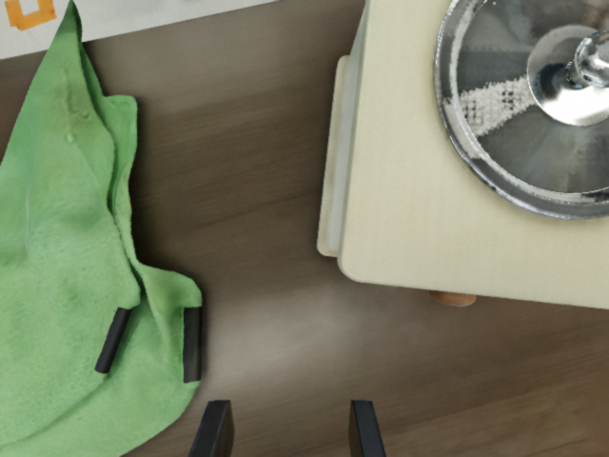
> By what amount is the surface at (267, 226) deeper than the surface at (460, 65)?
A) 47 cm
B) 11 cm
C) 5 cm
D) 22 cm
B) 11 cm
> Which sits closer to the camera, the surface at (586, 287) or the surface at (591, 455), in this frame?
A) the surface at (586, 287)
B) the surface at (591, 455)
A) the surface at (586, 287)
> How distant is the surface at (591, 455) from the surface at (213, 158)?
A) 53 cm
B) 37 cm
B) 37 cm
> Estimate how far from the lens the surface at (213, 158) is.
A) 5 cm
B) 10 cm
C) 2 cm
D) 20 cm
D) 20 cm
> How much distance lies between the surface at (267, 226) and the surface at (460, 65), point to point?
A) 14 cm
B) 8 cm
A) 14 cm
